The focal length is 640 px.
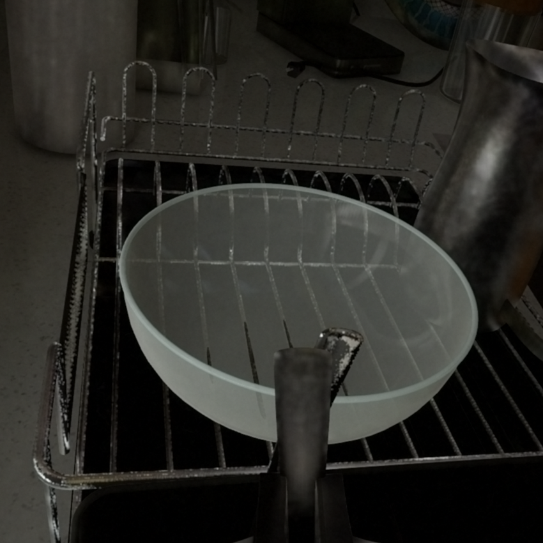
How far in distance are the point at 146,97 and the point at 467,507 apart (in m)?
0.77

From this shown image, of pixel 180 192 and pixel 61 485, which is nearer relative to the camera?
pixel 61 485

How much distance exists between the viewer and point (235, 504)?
193 mm

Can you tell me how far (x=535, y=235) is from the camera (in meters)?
0.38

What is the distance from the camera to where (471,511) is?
22.5 centimetres

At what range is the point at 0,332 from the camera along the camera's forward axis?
0.49 m

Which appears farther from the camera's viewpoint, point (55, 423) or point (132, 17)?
point (132, 17)

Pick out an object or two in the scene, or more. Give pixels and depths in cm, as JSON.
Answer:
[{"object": "dish rack", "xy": [151, 444], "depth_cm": 35.2}, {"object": "bowl", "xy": [218, 234], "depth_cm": 40.5}, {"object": "metal drinkware container", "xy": [532, 147], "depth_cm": 34.6}]

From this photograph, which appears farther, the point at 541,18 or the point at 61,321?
the point at 541,18

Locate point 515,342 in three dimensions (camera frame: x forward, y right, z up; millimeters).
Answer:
(471, 182, -53)

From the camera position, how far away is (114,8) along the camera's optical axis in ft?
2.12

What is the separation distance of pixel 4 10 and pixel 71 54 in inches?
14.70

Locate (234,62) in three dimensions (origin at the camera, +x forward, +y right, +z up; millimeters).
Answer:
(1045, -59, 337)

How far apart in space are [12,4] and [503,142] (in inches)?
20.30

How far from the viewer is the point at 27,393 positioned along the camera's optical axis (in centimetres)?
44.3

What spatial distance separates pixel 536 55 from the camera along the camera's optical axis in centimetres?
38.5

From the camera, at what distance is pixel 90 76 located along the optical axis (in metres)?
0.47
